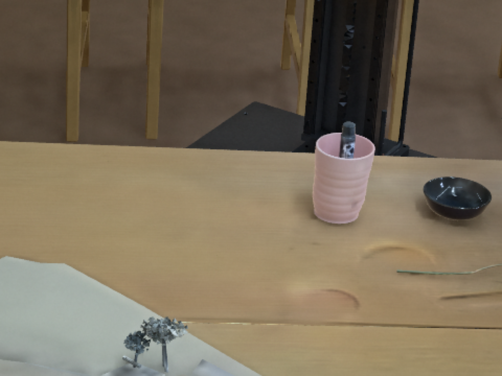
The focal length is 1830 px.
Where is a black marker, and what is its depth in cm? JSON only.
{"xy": [346, 135], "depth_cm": 236.6}
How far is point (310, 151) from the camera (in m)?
3.37
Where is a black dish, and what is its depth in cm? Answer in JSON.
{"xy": [448, 196], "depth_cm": 247.7}
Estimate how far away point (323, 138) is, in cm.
240.3
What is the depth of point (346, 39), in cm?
322.1
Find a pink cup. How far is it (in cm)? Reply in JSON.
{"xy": [336, 203], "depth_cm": 238.4}
